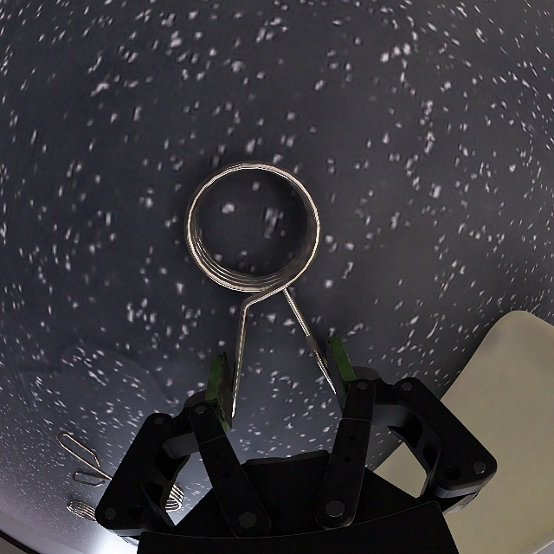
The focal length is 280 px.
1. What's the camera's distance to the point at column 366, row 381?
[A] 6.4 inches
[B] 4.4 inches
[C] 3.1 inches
B
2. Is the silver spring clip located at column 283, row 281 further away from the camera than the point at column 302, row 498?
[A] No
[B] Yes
B
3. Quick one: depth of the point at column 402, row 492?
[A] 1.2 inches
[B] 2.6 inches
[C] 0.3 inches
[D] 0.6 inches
B
